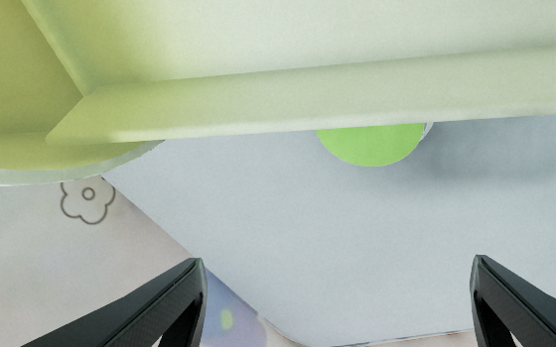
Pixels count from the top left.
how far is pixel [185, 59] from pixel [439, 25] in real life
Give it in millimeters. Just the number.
51
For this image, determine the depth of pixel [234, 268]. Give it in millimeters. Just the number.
476
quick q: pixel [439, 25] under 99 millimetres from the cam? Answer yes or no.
yes
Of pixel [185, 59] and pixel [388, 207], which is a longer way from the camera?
pixel [388, 207]
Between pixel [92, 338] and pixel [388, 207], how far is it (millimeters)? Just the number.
299
